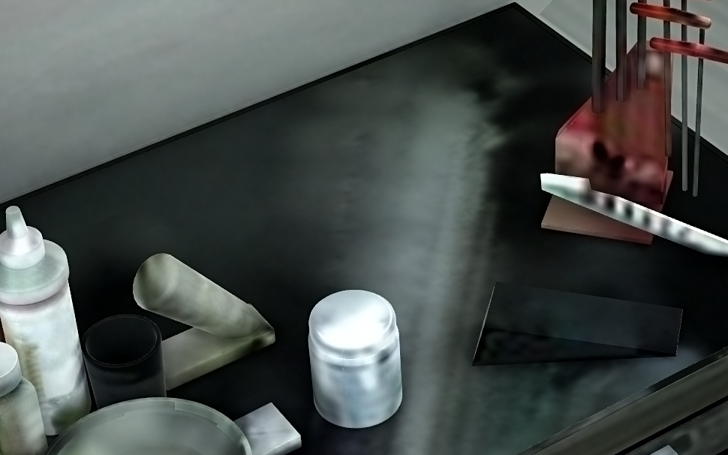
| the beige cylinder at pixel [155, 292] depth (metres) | 1.30 |
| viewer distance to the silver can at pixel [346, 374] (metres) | 1.27 |
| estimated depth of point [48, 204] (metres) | 1.52 |
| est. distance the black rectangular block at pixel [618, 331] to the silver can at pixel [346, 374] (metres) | 0.21 |
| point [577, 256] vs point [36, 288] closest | point [36, 288] |
